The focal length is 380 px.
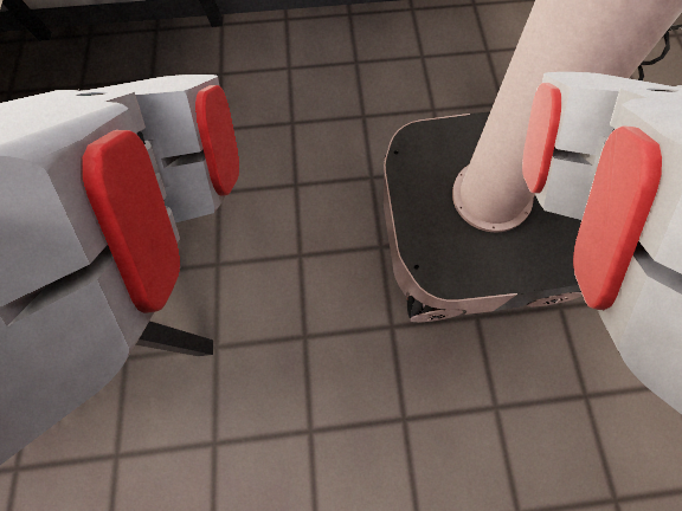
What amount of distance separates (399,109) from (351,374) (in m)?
0.89

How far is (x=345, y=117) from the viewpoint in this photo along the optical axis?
1315mm

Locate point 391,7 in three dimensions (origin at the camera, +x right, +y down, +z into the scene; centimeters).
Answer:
(20.1, -96.7, 147.1)

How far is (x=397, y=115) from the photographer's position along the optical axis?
1.30m

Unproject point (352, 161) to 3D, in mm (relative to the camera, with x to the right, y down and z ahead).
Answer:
(42, -310, 1255)

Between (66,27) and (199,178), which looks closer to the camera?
(199,178)

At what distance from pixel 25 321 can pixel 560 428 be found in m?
1.16

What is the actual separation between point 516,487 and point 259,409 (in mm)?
678

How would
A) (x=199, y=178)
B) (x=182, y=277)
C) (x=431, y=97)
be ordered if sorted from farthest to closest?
(x=431, y=97)
(x=182, y=277)
(x=199, y=178)

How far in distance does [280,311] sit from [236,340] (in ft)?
0.46

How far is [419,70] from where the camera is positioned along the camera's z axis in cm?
135.7

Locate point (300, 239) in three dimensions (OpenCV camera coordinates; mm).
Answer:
(-118, -49, 1179)

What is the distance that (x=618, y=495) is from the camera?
2.853ft

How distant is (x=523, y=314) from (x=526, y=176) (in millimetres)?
1040

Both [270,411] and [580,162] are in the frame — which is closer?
[580,162]

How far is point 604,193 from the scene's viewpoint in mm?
64

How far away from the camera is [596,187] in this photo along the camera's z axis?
6.8 cm

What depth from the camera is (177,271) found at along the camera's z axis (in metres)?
0.09

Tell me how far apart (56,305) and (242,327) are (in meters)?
1.09

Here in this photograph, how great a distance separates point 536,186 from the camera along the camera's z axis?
109mm

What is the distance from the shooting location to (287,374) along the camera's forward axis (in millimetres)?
1050

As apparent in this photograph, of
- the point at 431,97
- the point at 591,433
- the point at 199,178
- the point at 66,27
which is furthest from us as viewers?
the point at 66,27
